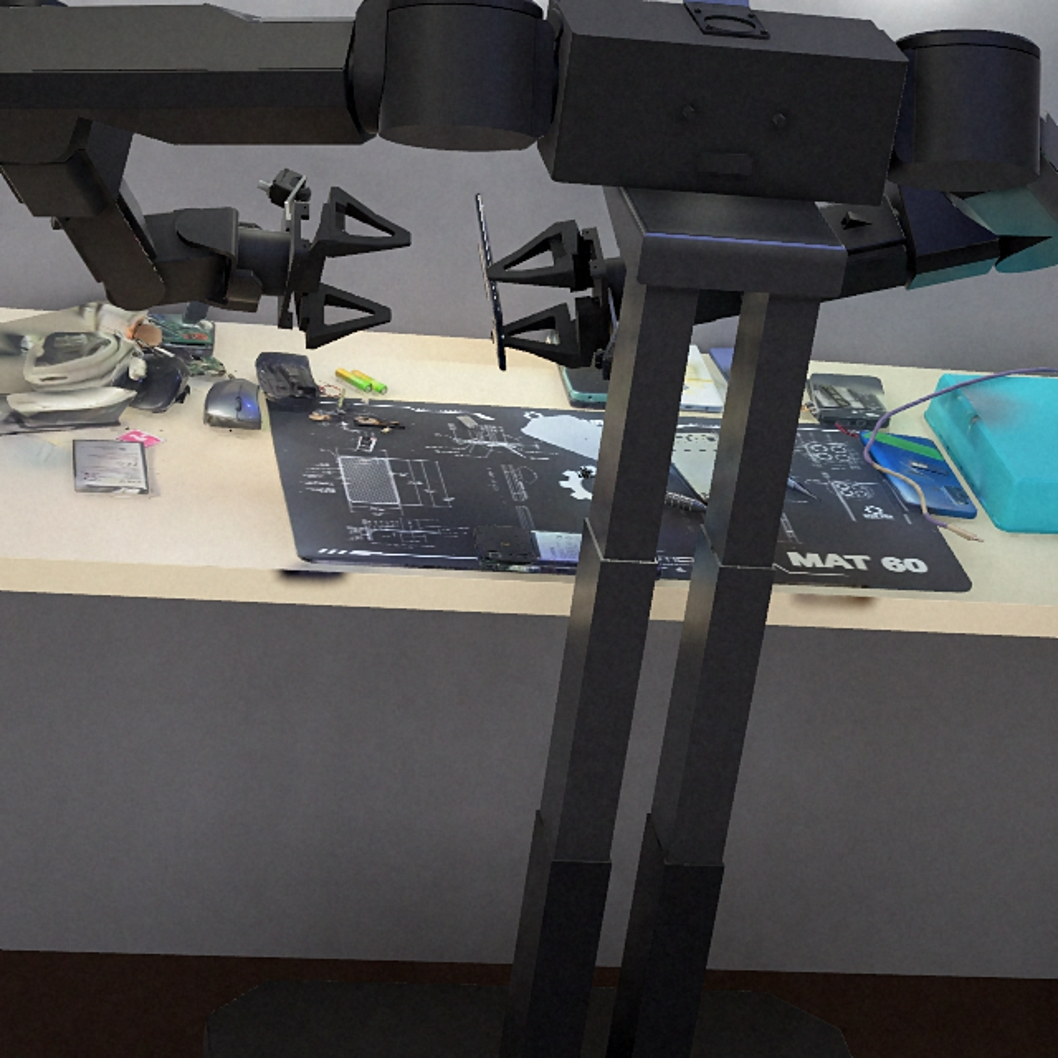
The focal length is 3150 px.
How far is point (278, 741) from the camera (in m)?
3.309
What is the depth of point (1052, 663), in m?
3.408
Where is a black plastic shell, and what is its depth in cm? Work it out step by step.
Location: (295, 387)
Edges: (257, 379), (313, 379)
Span in the image = 313 - 257 = 56 px
Physical span ≈ 5.3 cm
Depth = focal length × physical span / span in the image = 3150 × 5.3 / 56 = 298.1 cm
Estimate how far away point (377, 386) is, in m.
2.975
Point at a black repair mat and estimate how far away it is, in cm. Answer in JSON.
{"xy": [422, 506], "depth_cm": 275.8}
